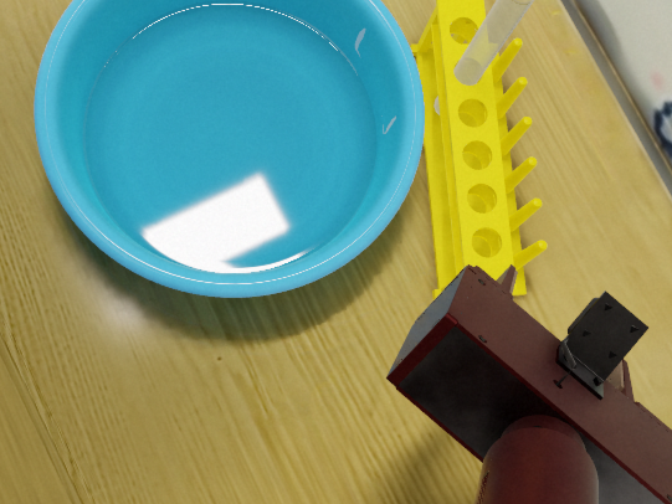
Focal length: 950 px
Question: Between the blue plastic basin seen at (290, 118) and the spot at pixel (477, 389), what's closest to the camera? Return JSON.
Answer: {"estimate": "spot at pixel (477, 389)"}

Question: Which is closer: the clear test tube seen at (508, 18), the spot at pixel (195, 432)? Return JSON.
Answer: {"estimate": "clear test tube seen at (508, 18)"}

Question: Distance of the spot at pixel (19, 225) from the lens (centimetres)? Return JSON.
Answer: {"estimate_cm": 70.3}

Question: depth from camera for the spot at pixel (290, 427)
In centimetres, please. Return JSON.
Answer: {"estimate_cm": 69.7}

Question: How far is the spot at pixel (569, 301) from where the picture was taken (centimetres)? Return JSON.
Answer: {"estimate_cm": 74.5}

Question: State how much farther from the camera the spot at pixel (63, 390) is than the spot at pixel (573, 418). In centimetres, please. Return JSON.
Answer: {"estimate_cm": 28.2}

Question: What's the distance between the clear test tube seen at (508, 18) and the spot at pixel (477, 389) (centimetres)? Return JSON.
Answer: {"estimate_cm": 27.2}

